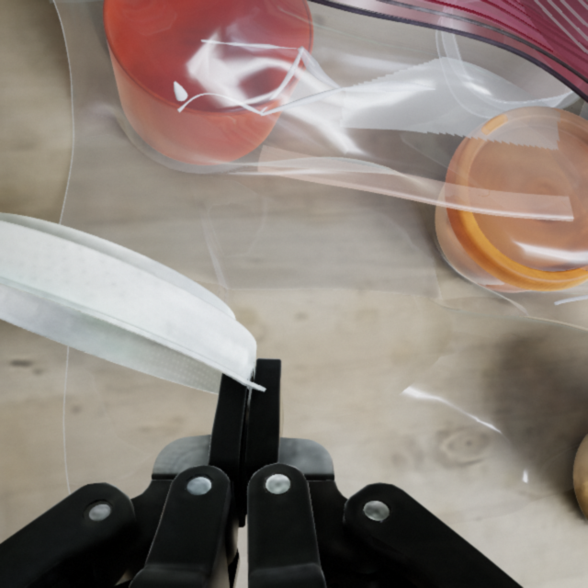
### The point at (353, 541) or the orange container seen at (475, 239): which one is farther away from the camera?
In terms of distance to the camera, between the point at (353, 541) and the orange container seen at (475, 239) the larger belongs to the orange container seen at (475, 239).

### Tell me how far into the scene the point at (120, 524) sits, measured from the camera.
The depth at the point at (120, 524) is 4.3 inches.

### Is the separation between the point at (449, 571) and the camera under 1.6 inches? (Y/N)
N

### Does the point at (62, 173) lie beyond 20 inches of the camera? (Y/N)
N

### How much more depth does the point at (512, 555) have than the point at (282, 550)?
The front-to-back separation from the point at (282, 550) back to the point at (512, 555) is 5.8 inches.

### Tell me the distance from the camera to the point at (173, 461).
The camera sees the point at (173, 461) at a depth of 5.0 inches.

